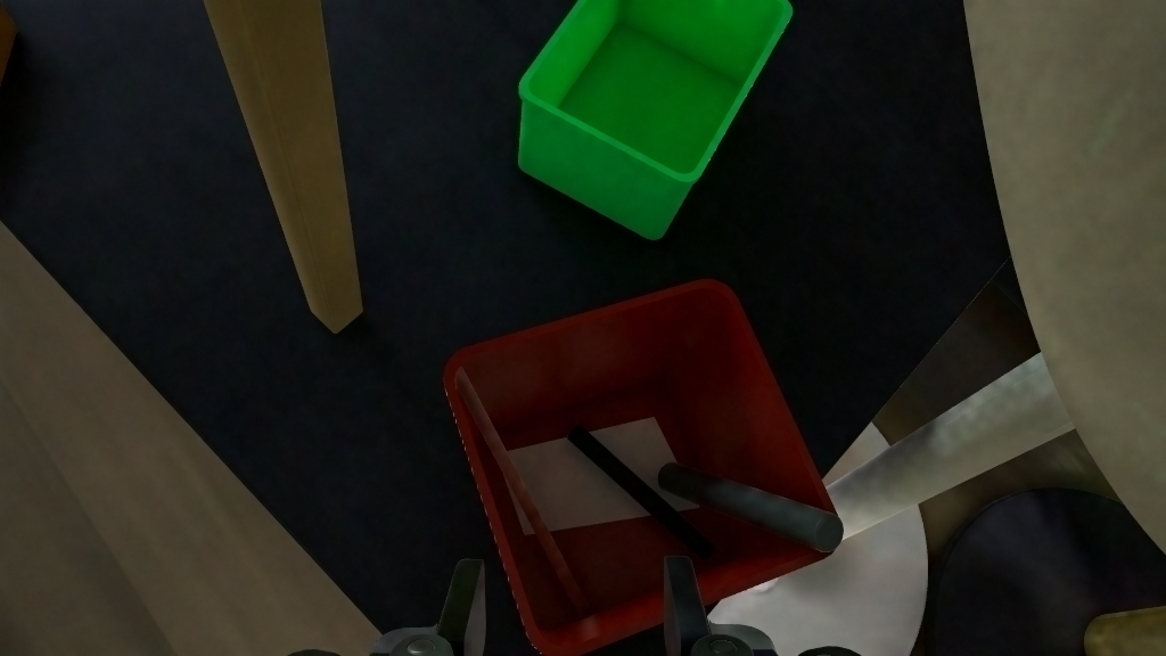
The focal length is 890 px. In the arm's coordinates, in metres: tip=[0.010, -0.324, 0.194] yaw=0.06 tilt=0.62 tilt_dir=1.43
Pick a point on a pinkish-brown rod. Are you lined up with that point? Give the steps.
Pinkish-brown rod: pixel (568, 577)
Where the gripper would land if lowered straight down: (529, 627)
Error right in the picture ≈ 0.024 m
Error up in the picture ≈ 0.027 m
Picture right, in the arm's axes = (cos(yaw), sin(yaw)) = (cos(0.06), sin(0.06)) = (0.998, 0.060)
Picture up, in the arm's axes = (-sin(yaw), cos(yaw)) = (-0.060, 0.998)
Move = error right × picture right + error up × picture up = 0.024 × (0.998, 0.060) + 0.027 × (-0.060, 0.998) = (0.022, 0.028) m
Goal = tip + move = (0.010, -0.324) + (0.022, 0.028) = (0.032, -0.296) m
Length of the move = √(0.022² + 0.028²) = 0.036 m
Lined up (within 0.02 m)? 0.036 ≥ 0.02, so no
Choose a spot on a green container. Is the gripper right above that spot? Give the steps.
Green container: pixel (682, 78)
Where the gripper would land if lowered straight down: (529, 627)
Error right in the picture ≈ 0.095 m
Error up in the picture ≈ 0.335 m
Picture right, in the arm's axes = (cos(yaw), sin(yaw)) = (cos(0.06), sin(0.06)) = (0.998, 0.060)
Picture up, in the arm's axes = (-sin(yaw), cos(yaw)) = (-0.060, 0.998)
Move = error right × picture right + error up × picture up = 0.095 × (0.998, 0.060) + 0.335 × (-0.060, 0.998) = (0.075, 0.340) m
Goal = tip + move = (0.010, -0.324) + (0.075, 0.340) = (0.085, 0.016) m
Length of the move = √(0.075² + 0.340²) = 0.348 m
Lined up (within 0.02 m)? 0.348 ≥ 0.02, so no
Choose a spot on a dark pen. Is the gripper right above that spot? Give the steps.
Dark pen: pixel (640, 489)
Where the gripper would land if lowered straight down: (529, 627)
Error right in the picture ≈ 0.060 m
Error up in the picture ≈ 0.072 m
Picture right, in the arm's axes = (cos(yaw), sin(yaw)) = (cos(0.06), sin(0.06)) = (0.998, 0.060)
Picture up, in the arm's axes = (-sin(yaw), cos(yaw)) = (-0.060, 0.998)
Move = error right × picture right + error up × picture up = 0.060 × (0.998, 0.060) + 0.072 × (-0.060, 0.998) = (0.056, 0.075) m
Goal = tip + move = (0.010, -0.324) + (0.056, 0.075) = (0.066, -0.249) m
Length of the move = √(0.056² + 0.075²) = 0.094 m
Lined up (within 0.02 m)? 0.094 ≥ 0.02, so no
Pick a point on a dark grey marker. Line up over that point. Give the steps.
Dark grey marker: pixel (829, 525)
Where the gripper would land if lowered straight down: (529, 627)
Error right in the picture ≈ 0.118 m
Error up in the picture ≈ 0.039 m
Picture right, in the arm's axes = (cos(yaw), sin(yaw)) = (cos(0.06), sin(0.06)) = (0.998, 0.060)
Picture up, in the arm's axes = (-sin(yaw), cos(yaw)) = (-0.060, 0.998)
Move = error right × picture right + error up × picture up = 0.118 × (0.998, 0.060) + 0.039 × (-0.060, 0.998) = (0.115, 0.046) m
Goal = tip + move = (0.010, -0.324) + (0.115, 0.046) = (0.125, -0.278) m
Length of the move = √(0.115² + 0.046²) = 0.124 m
Already lined up (within 0.02 m)? 0.124 ≥ 0.02, so no
